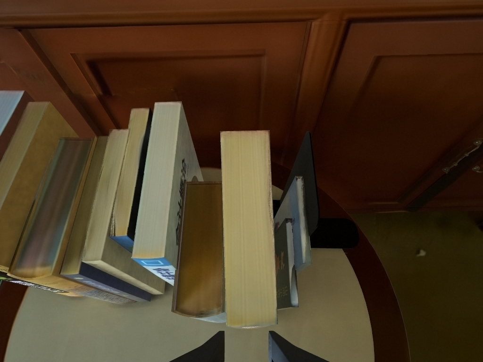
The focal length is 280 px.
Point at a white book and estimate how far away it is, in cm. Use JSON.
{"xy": [172, 140], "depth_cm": 27.9}
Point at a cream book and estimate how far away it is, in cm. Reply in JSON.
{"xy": [117, 261], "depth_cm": 27.2}
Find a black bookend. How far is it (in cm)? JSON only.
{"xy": [345, 231], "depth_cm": 46.9}
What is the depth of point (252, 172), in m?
0.256
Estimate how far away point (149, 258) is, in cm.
22.2
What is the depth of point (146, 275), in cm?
35.1
